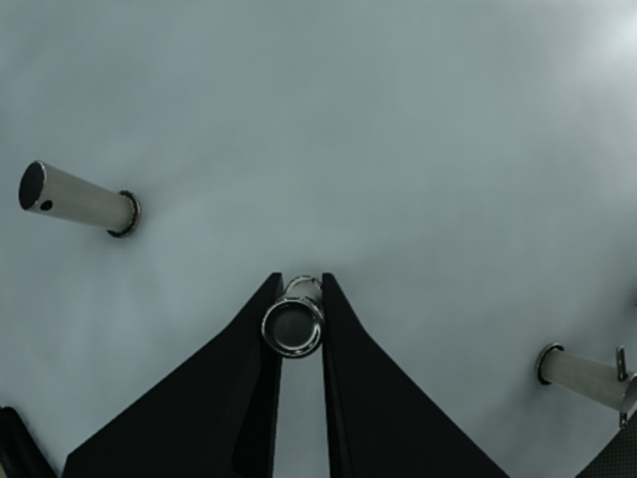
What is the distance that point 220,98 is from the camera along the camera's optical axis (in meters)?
0.138

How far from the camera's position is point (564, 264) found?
0.130 meters

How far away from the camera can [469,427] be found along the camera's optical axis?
0.121 meters

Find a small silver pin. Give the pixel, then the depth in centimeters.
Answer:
[304,324], 5.6 centimeters

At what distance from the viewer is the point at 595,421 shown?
0.385ft

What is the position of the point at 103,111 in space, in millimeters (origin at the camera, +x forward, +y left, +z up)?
(139, 136, 81)

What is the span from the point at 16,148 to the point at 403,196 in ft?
0.941

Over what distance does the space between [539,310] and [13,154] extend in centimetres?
38.4

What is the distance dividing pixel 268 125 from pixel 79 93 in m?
0.152

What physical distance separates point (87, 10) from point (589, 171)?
1.422 feet

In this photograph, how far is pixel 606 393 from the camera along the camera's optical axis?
2.73 inches

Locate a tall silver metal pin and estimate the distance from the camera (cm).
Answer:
[37,186], 6.7 cm

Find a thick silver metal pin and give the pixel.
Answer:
(550, 364)

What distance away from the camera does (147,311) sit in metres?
0.127

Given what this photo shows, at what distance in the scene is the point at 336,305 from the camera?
6.7cm

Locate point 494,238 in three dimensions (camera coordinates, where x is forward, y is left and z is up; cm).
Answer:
(13.1, -9.0, 0.0)

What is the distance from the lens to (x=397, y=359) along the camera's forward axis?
125mm
